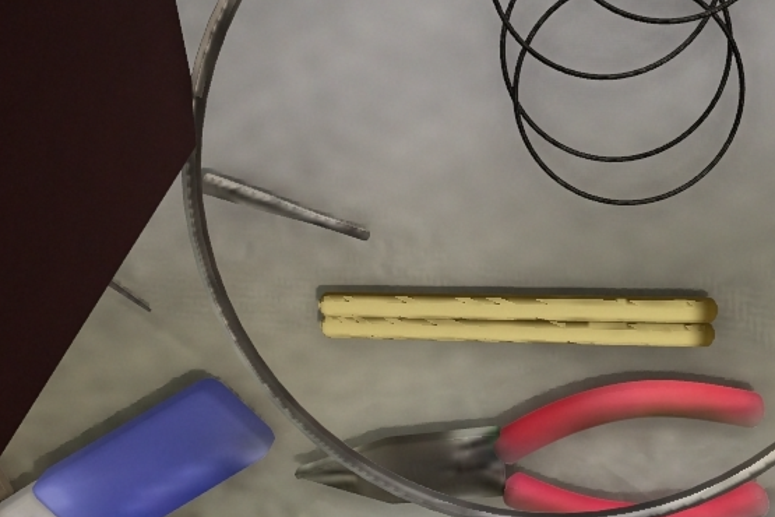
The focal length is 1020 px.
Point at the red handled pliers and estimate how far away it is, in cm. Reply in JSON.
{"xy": [430, 456], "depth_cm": 29.5}
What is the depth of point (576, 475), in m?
0.305
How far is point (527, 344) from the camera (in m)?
0.292
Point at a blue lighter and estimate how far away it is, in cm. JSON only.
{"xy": [173, 436], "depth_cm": 29.2}
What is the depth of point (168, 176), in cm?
7.8
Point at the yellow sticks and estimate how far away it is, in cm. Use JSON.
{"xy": [384, 315], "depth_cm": 28.2}
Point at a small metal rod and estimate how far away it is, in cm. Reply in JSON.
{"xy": [211, 180], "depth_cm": 27.4}
